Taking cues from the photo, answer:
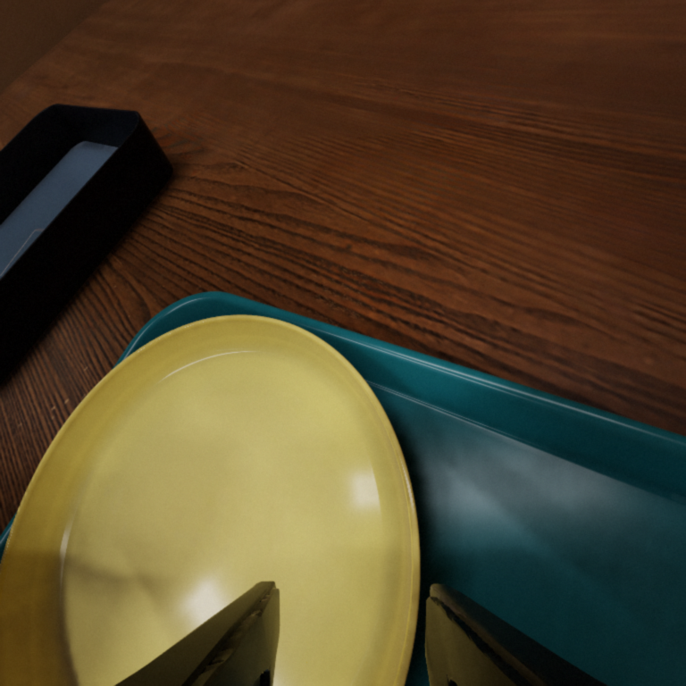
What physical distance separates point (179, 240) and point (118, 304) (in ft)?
0.207

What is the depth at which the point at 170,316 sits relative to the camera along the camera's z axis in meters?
0.189

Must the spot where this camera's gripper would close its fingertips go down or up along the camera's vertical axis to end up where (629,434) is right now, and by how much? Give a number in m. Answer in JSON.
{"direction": "up", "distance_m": 0.025}

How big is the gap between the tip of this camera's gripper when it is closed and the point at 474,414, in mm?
86

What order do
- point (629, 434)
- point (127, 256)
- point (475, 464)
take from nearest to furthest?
point (629, 434)
point (475, 464)
point (127, 256)

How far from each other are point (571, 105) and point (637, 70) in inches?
1.48

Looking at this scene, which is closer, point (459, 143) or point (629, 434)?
point (629, 434)

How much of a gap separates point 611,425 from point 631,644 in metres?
0.062

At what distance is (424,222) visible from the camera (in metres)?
0.181

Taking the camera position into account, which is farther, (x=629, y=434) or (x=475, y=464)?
(x=475, y=464)

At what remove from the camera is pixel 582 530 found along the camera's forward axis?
0.353 ft

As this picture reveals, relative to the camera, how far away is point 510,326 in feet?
0.475

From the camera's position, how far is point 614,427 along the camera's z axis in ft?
0.340

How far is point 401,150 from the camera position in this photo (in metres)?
0.210

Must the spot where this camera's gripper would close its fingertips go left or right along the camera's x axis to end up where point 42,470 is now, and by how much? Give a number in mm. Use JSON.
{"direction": "left", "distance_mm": 149}

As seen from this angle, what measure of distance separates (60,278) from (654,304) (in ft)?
1.144

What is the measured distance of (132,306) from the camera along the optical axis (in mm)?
229

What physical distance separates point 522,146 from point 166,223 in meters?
0.250

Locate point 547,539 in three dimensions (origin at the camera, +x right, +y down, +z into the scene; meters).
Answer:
(0.068, 0.065, 0.110)

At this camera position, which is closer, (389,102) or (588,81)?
(588,81)

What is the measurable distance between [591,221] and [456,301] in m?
0.071

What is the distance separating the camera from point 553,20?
21.5cm

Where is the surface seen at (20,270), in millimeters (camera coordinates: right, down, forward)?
(-213, -48, 217)

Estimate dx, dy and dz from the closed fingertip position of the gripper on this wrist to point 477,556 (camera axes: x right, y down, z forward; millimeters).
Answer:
(45, 20, 49)

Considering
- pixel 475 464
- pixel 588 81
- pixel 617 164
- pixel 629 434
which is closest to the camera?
pixel 629 434

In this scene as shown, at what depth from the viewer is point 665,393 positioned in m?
0.118

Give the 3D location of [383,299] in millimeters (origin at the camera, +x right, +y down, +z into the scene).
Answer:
(21, -22, 170)
